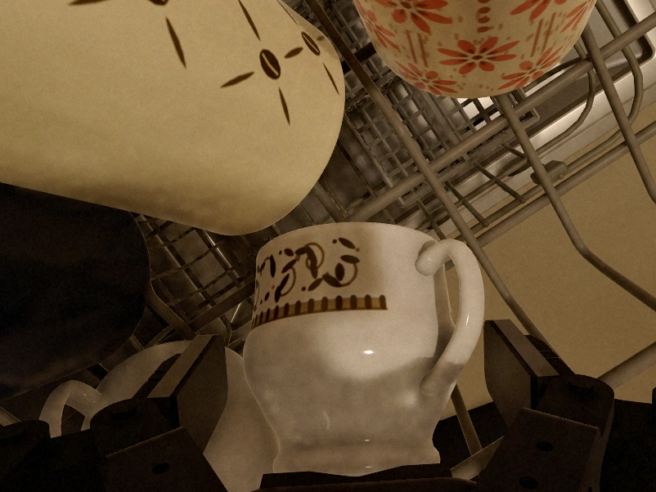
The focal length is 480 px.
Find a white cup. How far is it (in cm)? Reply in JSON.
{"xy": [355, 345], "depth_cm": 12.1}
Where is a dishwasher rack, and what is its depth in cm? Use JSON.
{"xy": [632, 369], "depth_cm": 13.3}
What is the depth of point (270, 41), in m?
0.12
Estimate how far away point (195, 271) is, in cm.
54.1
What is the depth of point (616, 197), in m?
0.69
